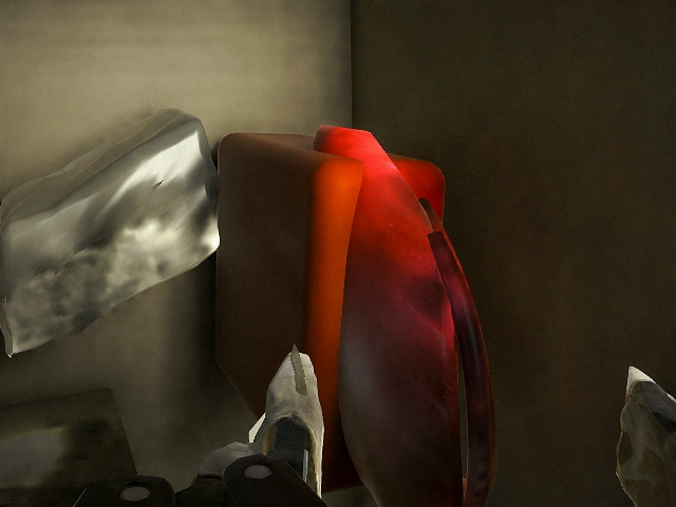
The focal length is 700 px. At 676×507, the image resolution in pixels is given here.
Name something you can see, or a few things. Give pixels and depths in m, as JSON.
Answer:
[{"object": "small white packet", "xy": [148, 170], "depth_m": 0.229}]

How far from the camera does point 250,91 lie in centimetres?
31.3

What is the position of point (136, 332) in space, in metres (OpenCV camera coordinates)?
(-0.091, 0.035, 0.316)

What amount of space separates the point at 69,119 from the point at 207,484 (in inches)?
8.25

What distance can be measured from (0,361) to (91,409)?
44mm

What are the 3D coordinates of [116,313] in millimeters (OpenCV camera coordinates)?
(-98, 26, 311)

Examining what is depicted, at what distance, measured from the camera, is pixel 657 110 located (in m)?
0.172

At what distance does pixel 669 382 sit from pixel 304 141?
157mm

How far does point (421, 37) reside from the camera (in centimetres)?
26.8

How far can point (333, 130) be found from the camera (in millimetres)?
226

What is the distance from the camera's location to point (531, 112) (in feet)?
0.704

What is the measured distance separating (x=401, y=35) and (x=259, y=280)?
11.4 cm

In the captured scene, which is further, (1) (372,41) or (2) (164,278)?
(1) (372,41)

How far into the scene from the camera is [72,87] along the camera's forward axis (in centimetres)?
28.3

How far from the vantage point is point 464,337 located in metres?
0.188

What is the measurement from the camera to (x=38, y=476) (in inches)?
9.65

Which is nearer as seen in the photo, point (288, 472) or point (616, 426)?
point (288, 472)
